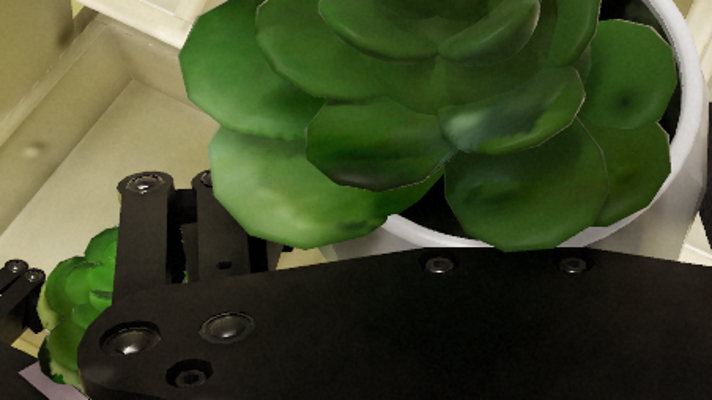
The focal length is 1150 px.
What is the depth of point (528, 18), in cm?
13.1
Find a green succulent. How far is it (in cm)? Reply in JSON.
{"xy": [460, 88], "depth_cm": 13.8}
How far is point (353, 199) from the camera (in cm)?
15.2
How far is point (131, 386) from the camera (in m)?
0.115
